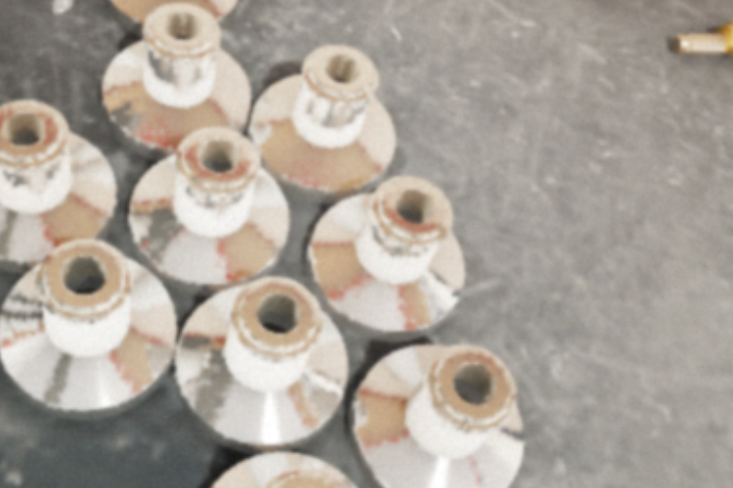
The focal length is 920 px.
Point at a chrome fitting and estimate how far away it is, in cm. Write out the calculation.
Pixel: (49, 328)
Edges: (23, 398), (149, 272)
Size in the image = sqrt((149 - 23)^2 + (398 - 272)^2) = 178 px
Real size: about 5.6 cm
Depth = focal length * real size / size in the image = 920 * 5.6 / 178 = 28.9 cm
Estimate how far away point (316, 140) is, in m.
0.336
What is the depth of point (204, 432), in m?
0.288
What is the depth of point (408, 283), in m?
0.313
